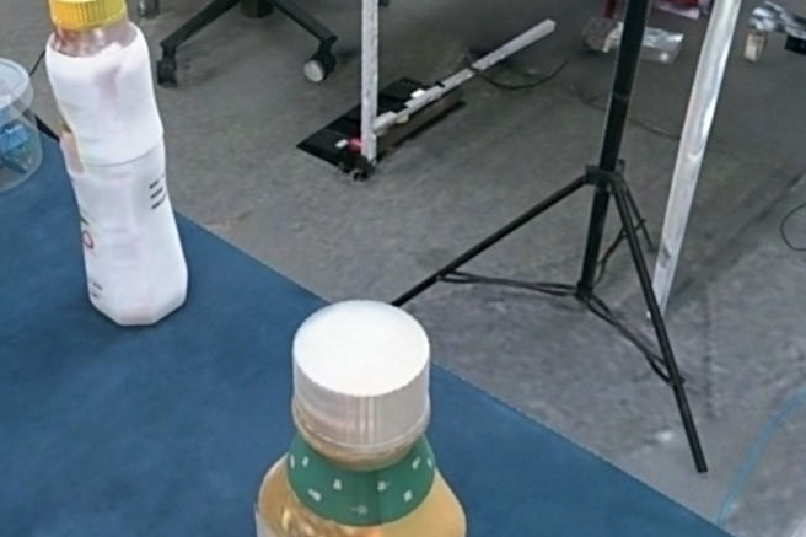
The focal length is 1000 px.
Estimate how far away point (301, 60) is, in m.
2.40
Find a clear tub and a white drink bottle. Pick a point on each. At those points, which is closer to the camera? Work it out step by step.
Clear tub: pixel (12, 149), depth ≈ 75.7 cm
White drink bottle: pixel (106, 168), depth ≈ 57.0 cm
Compare the depths: 57.0 < 75.7
Answer: white drink bottle
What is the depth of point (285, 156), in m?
2.09
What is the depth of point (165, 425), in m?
0.58
